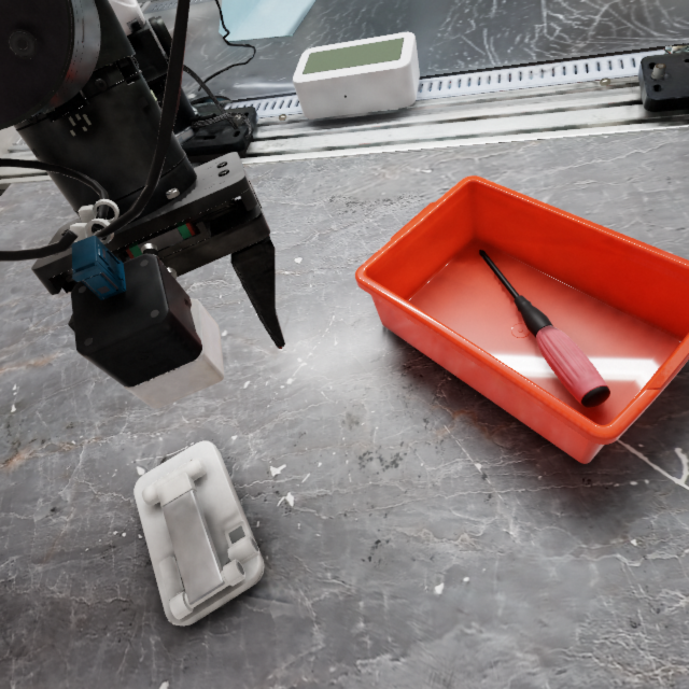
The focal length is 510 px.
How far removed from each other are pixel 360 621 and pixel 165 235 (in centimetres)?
24.0

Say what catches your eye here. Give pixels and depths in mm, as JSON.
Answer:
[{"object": "white plastic holder", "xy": [181, 525], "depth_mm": 331}, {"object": "screwdriver", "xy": [577, 379], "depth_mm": 324}, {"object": "white digital timer", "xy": [364, 61], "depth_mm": 555}]

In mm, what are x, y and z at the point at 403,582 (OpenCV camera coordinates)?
(35, 142, 305)

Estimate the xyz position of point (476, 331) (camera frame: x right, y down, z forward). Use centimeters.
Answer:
(10.0, -1.0, 38.8)

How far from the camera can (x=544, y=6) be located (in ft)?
2.047

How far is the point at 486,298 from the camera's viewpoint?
1.320 ft

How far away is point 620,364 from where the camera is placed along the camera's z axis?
346mm

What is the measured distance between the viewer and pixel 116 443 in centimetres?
41.3

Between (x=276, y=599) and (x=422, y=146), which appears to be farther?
(x=422, y=146)

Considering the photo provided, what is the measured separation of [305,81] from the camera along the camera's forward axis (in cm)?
56.4

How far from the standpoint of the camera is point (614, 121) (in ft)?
1.602

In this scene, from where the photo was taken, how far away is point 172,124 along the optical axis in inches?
5.07

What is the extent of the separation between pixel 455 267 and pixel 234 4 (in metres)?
0.662

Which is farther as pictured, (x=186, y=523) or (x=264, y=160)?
(x=264, y=160)

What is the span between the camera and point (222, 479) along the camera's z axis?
35.6cm

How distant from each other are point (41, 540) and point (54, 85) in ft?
1.171

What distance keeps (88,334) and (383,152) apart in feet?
1.484

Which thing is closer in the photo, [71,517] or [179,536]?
[179,536]
